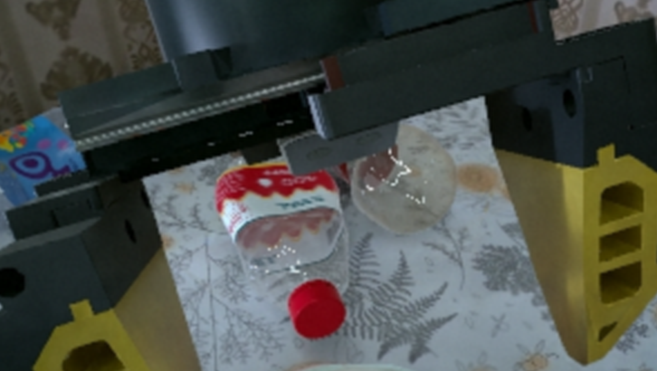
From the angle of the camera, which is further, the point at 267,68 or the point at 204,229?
the point at 204,229

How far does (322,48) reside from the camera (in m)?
0.127

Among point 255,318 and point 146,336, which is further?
point 255,318

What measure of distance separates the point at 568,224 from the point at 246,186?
0.331 metres

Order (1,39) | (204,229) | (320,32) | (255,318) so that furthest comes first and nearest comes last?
(1,39) → (204,229) → (255,318) → (320,32)

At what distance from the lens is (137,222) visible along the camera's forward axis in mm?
169

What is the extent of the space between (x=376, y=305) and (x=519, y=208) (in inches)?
10.03

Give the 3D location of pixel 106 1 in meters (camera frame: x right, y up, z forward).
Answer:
(-0.208, 0.173, 0.646)

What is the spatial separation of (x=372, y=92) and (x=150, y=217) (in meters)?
0.086

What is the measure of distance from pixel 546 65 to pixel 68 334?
0.346ft

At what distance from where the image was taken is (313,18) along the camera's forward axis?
0.414ft

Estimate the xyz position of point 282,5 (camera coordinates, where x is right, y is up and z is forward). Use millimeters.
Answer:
(-8, 34, 126)

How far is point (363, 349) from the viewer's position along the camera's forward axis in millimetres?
397

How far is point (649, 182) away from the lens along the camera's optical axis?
0.455 feet

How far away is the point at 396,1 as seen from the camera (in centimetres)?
12.4

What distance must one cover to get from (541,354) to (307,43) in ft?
1.038

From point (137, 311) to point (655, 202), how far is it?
11.5cm

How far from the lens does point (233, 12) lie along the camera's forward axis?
0.127 metres

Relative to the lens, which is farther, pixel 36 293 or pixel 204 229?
pixel 204 229

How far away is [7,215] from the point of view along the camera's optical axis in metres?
0.146

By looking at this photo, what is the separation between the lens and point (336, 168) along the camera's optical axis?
1.670ft

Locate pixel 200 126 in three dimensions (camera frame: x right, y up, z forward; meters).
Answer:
(-0.028, 0.013, 0.149)

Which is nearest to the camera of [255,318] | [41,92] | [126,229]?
[126,229]
